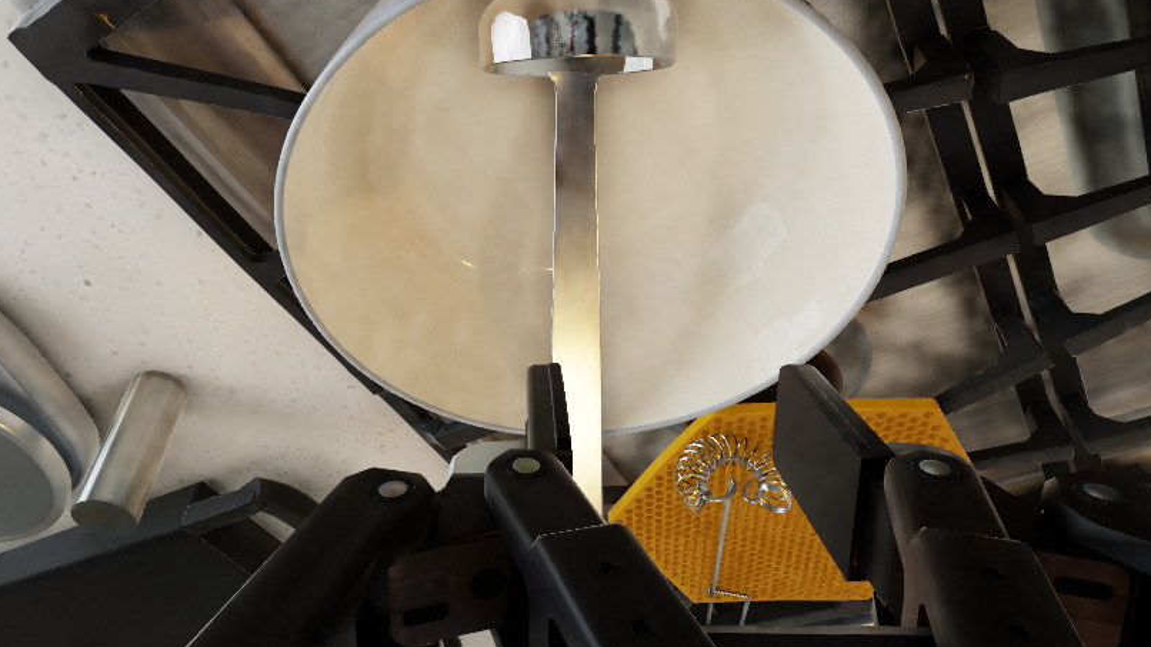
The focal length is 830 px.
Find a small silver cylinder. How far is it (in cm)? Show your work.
Pixel: (126, 482)
Edge pixels: (96, 533), (170, 374)
Span in pixels = √((170 − 96)² + (533 − 374)²) = 175 px
Physical span ≈ 8.6 cm
Distance from the camera = focal length × physical span / span in pixels = 830 × 8.6 / 175 = 40.8 cm
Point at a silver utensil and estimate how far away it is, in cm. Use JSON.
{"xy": [567, 50], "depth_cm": 21.3}
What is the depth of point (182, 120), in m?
0.337
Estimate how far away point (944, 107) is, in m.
0.314
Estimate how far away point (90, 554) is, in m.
0.517
